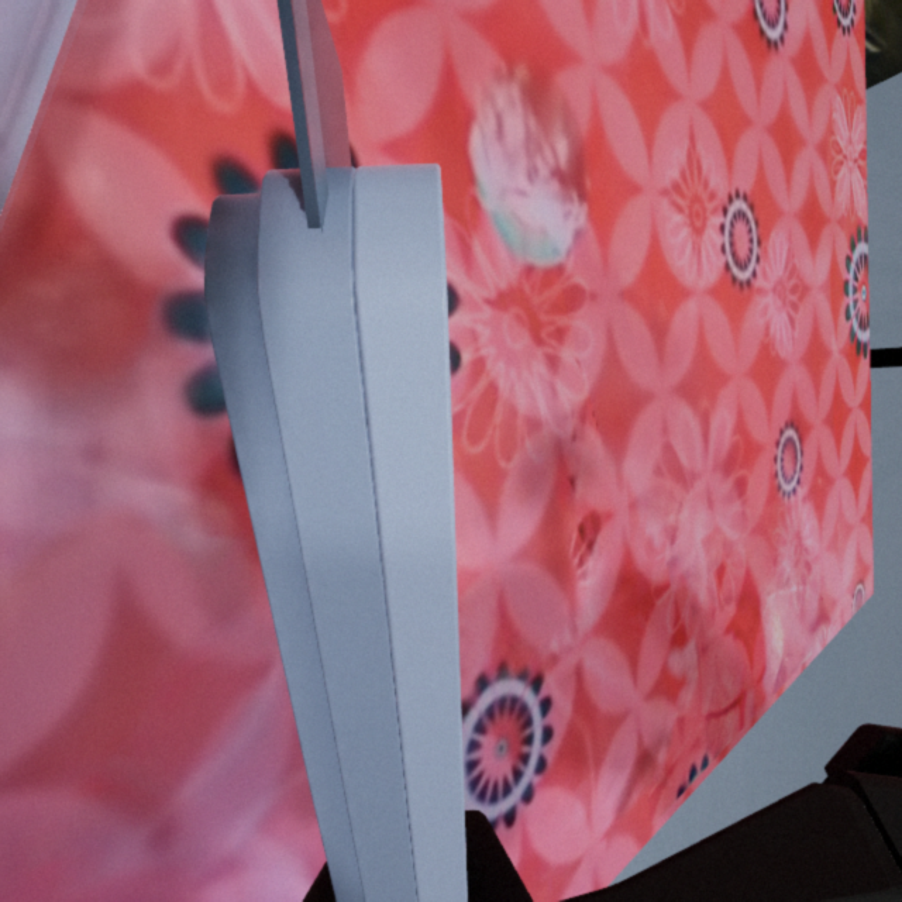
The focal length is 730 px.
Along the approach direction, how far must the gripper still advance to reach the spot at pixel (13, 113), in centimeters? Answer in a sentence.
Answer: Only counting the approach direction, the spot at pixel (13, 113) is forward of the fingertip plane by 3.3cm.
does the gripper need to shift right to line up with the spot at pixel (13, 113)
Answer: nope
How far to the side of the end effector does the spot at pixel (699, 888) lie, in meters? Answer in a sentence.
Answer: The TCP must translate sideways to align with the spot at pixel (699, 888), by 0.044m right.
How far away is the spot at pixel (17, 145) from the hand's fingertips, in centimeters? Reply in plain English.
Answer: Straight-line range from the fingertips to the spot at pixel (17, 145): 11.0cm.
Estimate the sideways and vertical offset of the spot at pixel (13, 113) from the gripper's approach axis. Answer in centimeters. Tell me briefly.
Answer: It's 5.4cm left and 9.5cm up.
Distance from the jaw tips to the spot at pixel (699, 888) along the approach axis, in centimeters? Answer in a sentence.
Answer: For the fingertips to be even with the spot at pixel (699, 888), the arm must advance 0.9cm.
